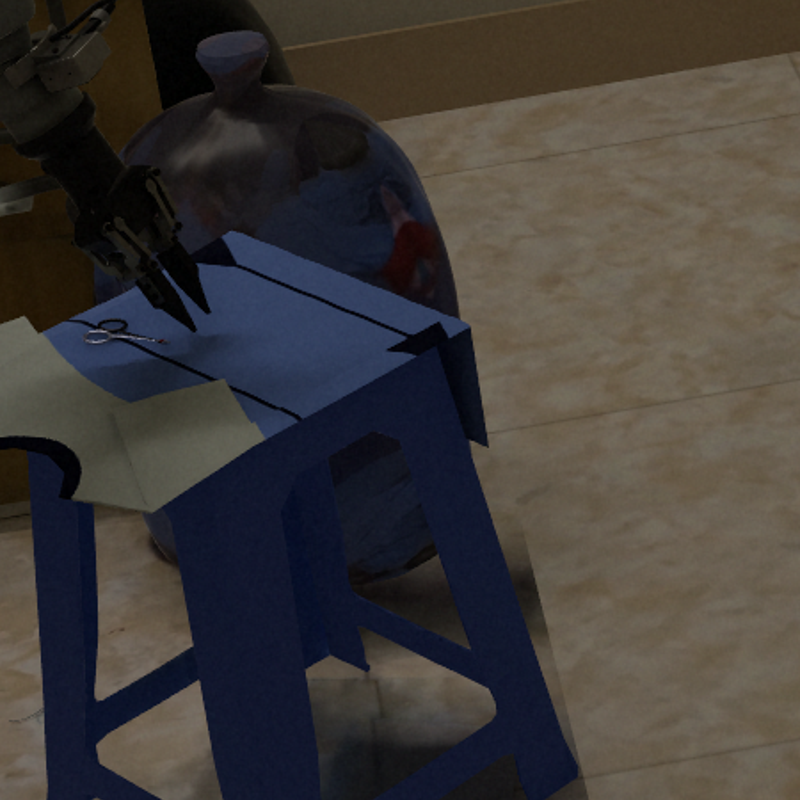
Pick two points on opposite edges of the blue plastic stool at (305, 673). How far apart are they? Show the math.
True size: about 41.5 cm
Endpoints: (44, 741), (524, 617)
Apparent size = sqrt((524 - 44)^2 + (741 - 617)^2) = 496 px
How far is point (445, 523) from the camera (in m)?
2.82
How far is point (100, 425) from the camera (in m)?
2.69
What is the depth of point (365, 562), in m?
3.25
